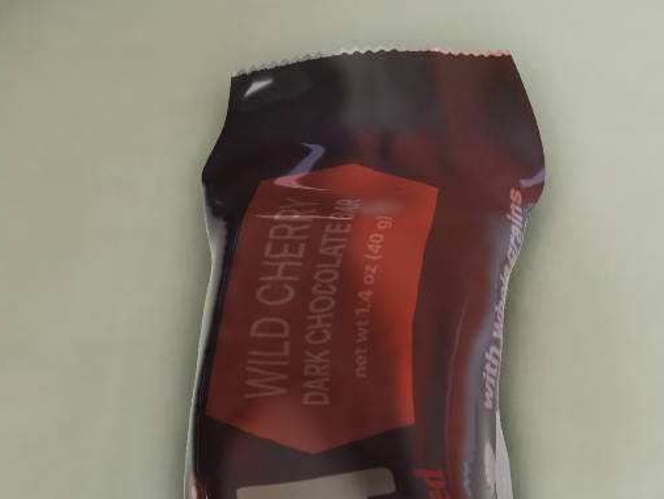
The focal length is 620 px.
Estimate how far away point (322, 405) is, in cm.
7.2
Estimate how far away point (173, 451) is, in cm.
8.5
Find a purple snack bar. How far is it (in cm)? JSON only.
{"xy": [331, 462], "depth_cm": 6.9}
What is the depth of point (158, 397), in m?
0.089
